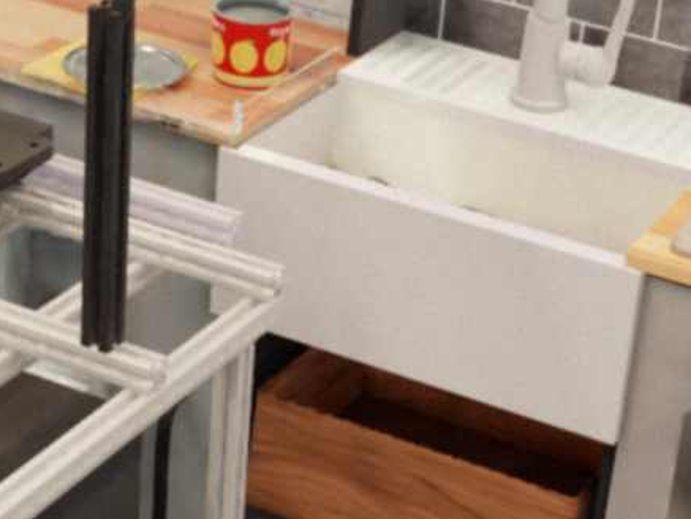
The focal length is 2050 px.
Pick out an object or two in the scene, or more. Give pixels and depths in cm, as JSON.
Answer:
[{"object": "tap lever", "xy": [601, 62], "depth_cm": 160.1}]

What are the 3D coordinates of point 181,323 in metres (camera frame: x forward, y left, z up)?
(1.665, 0.131, -0.051)

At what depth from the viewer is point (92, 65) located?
116.9 centimetres

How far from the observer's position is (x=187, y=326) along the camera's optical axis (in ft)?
5.46

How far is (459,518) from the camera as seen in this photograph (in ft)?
5.31

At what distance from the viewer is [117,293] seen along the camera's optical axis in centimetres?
124.5

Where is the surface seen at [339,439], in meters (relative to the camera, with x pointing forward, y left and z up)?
(1.646, 0.005, -0.143)

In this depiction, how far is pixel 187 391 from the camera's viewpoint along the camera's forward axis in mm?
1289

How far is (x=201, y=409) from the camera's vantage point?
1.69m

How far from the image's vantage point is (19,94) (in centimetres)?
165.4

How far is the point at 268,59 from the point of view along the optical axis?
1.62 meters
